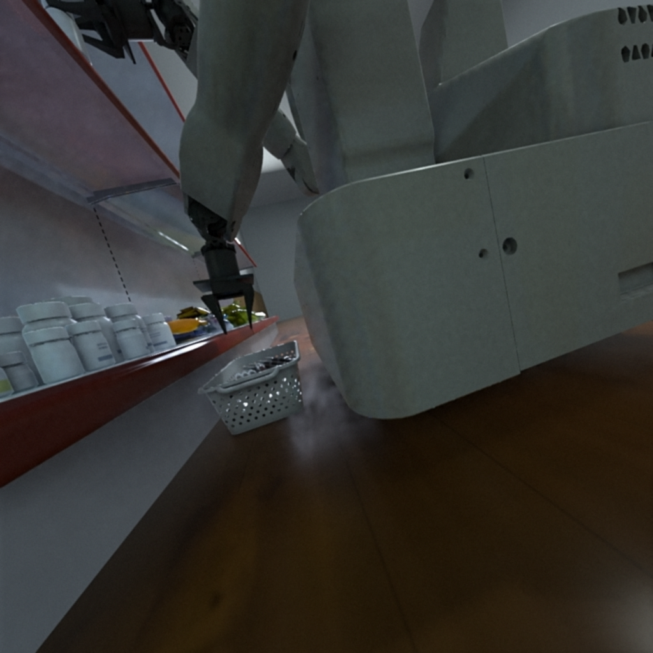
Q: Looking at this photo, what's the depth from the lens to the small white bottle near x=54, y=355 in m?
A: 0.224
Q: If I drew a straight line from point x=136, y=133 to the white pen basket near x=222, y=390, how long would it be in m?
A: 0.687
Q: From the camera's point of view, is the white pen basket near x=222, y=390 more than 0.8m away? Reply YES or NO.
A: NO
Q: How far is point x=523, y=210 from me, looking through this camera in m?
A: 0.174
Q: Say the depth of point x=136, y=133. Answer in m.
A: 0.515
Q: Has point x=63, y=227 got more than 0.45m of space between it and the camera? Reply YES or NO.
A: YES
